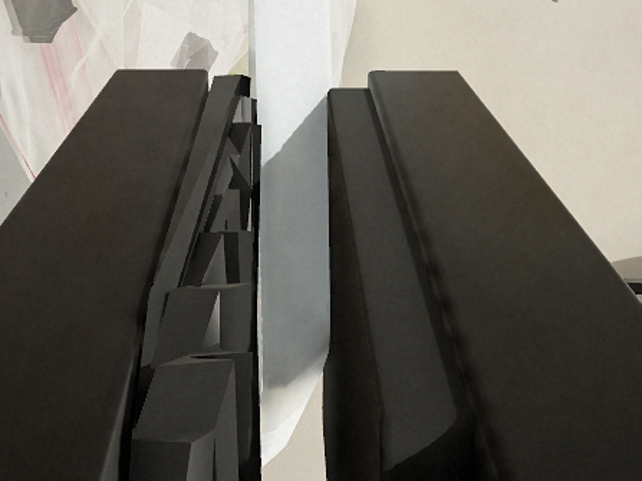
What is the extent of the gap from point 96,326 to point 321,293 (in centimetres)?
3.3

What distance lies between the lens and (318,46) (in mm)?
75

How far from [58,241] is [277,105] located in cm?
2.8

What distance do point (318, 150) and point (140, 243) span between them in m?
0.029

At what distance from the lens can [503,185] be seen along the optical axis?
0.177ft

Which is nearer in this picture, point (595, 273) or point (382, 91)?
point (595, 273)

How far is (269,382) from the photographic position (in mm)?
70

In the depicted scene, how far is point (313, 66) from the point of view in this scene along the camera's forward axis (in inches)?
2.94

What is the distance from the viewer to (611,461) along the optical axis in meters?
0.031

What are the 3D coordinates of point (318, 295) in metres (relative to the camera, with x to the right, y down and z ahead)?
(0.000, 0.004, 0.071)

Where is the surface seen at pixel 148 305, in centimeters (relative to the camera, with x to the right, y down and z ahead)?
(-0.6, 0.2, 4.0)

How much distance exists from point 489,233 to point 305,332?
0.024 meters

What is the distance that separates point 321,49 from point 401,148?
0.019 metres

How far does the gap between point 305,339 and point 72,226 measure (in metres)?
0.025

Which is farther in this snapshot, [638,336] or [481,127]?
[481,127]

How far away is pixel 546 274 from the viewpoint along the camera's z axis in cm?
4.4

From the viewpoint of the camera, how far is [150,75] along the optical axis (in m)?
0.074

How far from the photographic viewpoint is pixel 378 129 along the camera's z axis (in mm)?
66

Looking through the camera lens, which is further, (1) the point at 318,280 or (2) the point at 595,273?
(1) the point at 318,280

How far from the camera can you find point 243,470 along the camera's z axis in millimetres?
41

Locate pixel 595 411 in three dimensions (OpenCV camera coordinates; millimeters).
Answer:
(8, 5, 34)
